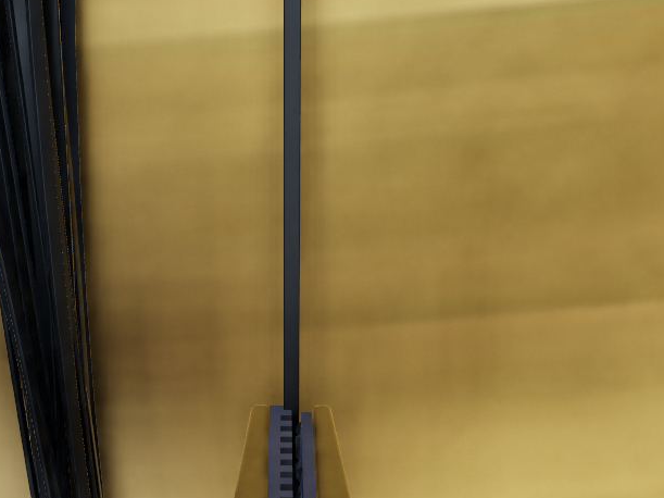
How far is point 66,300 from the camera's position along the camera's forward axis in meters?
0.203

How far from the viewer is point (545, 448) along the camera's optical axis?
0.774 feet

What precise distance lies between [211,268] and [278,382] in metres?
0.028

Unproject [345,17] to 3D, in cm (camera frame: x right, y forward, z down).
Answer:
(0.2, 20.7, -4.2)

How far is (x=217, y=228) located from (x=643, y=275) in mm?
83

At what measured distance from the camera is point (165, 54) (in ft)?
0.682

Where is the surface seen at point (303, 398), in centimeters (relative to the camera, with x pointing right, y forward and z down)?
(-0.6, 23.1, 3.0)

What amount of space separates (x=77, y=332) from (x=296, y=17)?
0.074 m

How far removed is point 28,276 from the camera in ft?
0.658

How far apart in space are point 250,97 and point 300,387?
60 millimetres

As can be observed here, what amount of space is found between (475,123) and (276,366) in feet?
0.203

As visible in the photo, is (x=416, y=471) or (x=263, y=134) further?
(x=416, y=471)

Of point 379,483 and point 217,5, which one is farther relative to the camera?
point 379,483

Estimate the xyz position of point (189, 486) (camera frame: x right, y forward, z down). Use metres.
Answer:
(-0.030, 0.236, 0.050)

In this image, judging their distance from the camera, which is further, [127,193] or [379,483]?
[379,483]

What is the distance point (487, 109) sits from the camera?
0.698 ft

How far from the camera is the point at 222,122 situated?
21.2 centimetres

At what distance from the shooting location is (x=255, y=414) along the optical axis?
0.671ft

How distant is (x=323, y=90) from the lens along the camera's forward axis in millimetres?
211

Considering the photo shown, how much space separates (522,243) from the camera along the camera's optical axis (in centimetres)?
22.1

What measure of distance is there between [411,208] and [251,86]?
3.8cm
